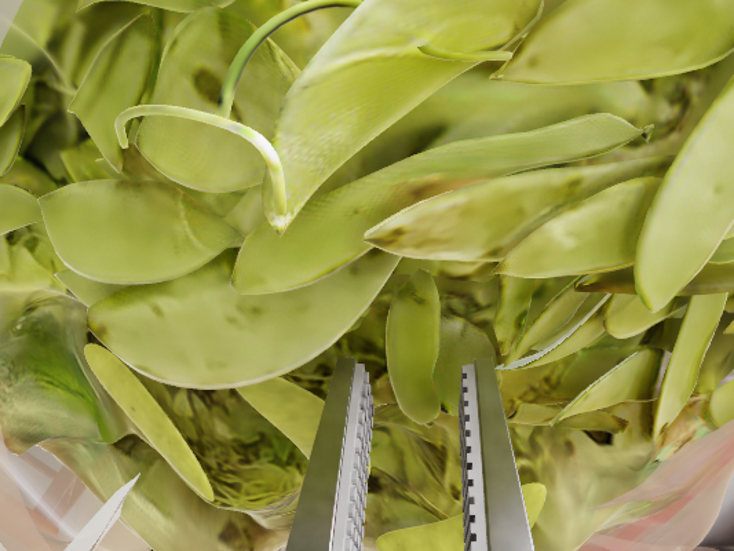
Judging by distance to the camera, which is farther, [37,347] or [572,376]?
[37,347]

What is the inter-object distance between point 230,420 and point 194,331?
0.073 meters

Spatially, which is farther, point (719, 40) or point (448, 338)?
point (448, 338)

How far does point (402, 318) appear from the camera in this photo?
0.360 ft

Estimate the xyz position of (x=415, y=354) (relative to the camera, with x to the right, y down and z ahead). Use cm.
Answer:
(1.2, 2.0, 11.6)

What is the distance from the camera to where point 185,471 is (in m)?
0.166

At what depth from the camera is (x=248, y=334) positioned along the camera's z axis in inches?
3.84

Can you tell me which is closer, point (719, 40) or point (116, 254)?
point (719, 40)

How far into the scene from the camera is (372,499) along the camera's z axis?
19.6cm

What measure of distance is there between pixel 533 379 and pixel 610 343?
0.027 metres

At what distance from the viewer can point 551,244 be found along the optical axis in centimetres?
7.9

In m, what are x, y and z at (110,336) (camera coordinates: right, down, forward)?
(-0.063, 0.016, 0.100)

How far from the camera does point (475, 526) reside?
80 millimetres

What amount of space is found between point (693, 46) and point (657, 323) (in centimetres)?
9.0

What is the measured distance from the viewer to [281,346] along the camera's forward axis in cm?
10.0

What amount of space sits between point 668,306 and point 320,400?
4.36 inches

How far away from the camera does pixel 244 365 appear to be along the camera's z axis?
10.2 cm
